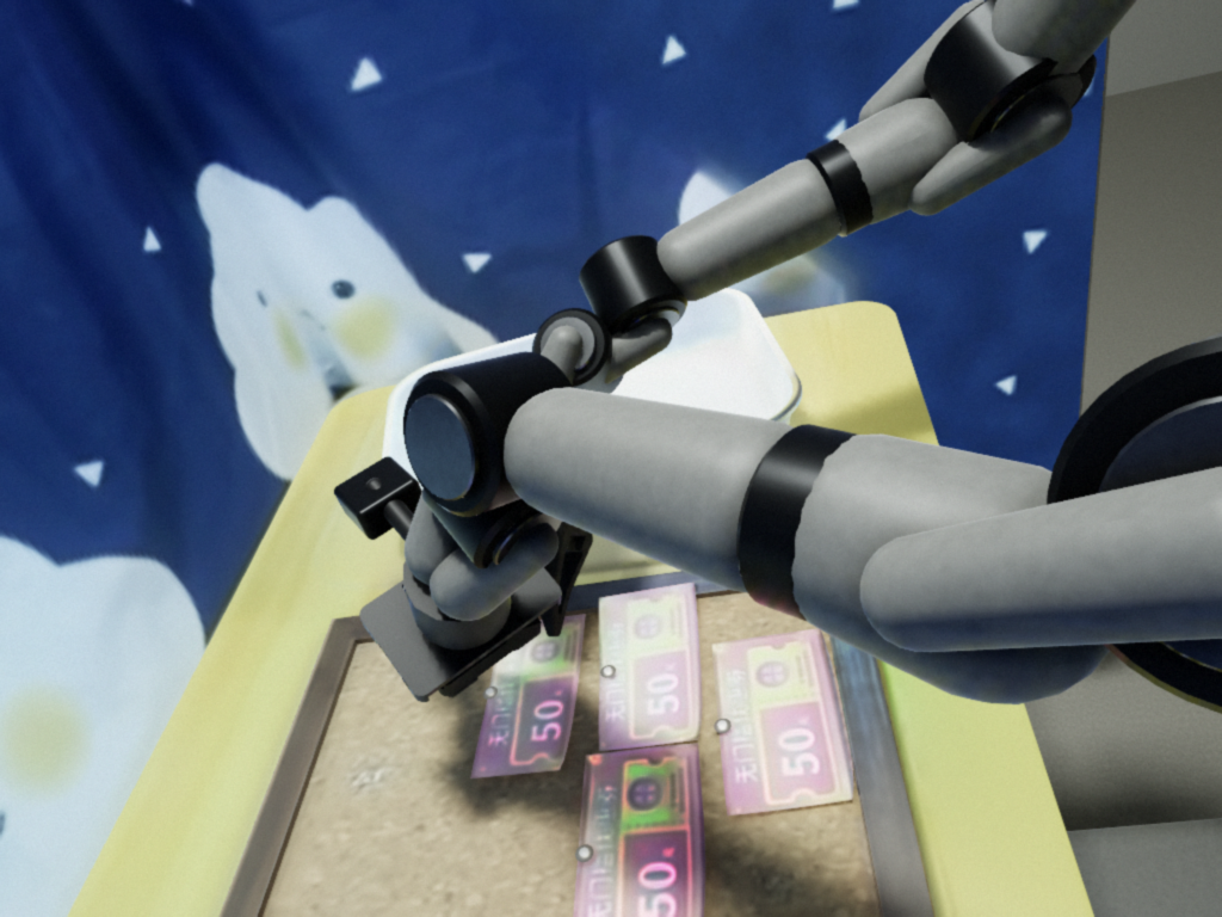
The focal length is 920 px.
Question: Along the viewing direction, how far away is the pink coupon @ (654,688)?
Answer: ~60.2cm

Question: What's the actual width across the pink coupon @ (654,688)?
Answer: ~7.1cm

